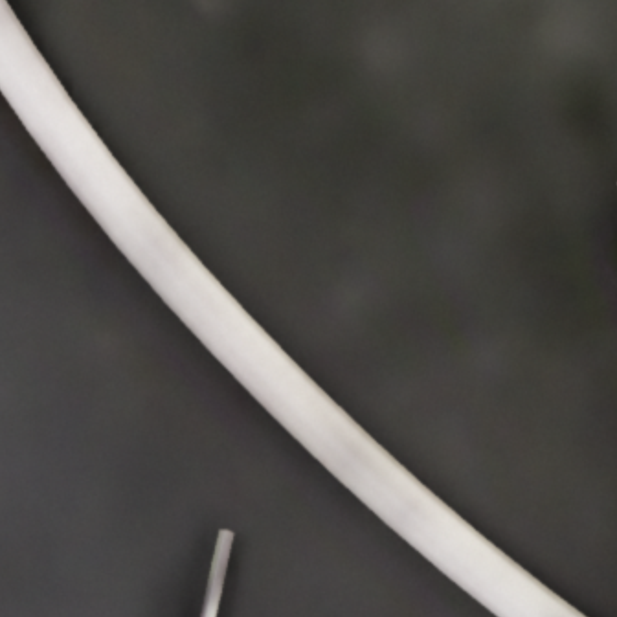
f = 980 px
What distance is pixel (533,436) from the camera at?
3.6 in

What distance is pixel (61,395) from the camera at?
3.4 in

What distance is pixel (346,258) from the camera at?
3.6 in

